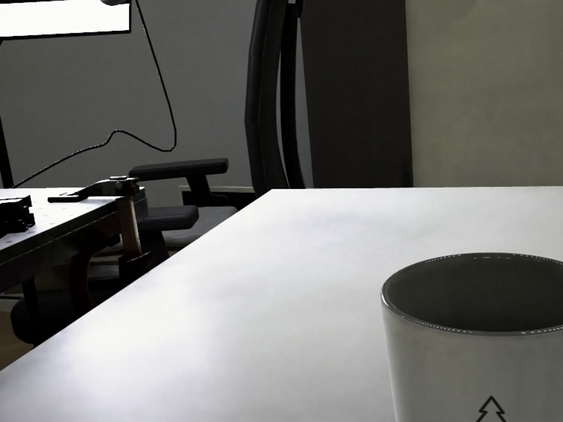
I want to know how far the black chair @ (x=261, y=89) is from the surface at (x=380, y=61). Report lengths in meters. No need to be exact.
0.7 meters.
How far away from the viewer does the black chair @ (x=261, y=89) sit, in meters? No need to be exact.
1.4 meters.
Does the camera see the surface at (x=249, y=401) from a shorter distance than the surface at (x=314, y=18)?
Yes.
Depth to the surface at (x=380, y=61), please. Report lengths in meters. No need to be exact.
2.0 meters.
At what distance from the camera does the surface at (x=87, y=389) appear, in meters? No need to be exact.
0.5 meters.
